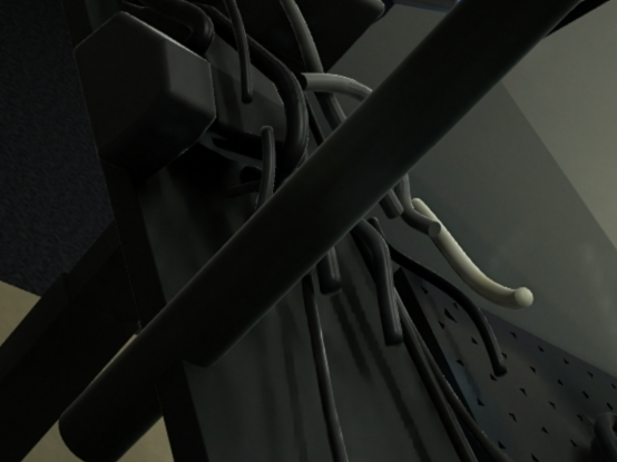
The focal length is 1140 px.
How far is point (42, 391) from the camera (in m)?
1.082
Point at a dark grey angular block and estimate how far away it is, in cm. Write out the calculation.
Location: (141, 100)
Opposite edges: (91, 131), (190, 50)
Span in the image = sqrt((190 - 91)**2 + (131 - 50)**2) = 128 px
Physical span ~ 5.2 cm
Depth = focal length * physical span / span in the image = 1140 * 5.2 / 128 = 46.3 cm
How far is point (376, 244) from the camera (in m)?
0.507
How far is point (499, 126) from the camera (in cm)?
106.1
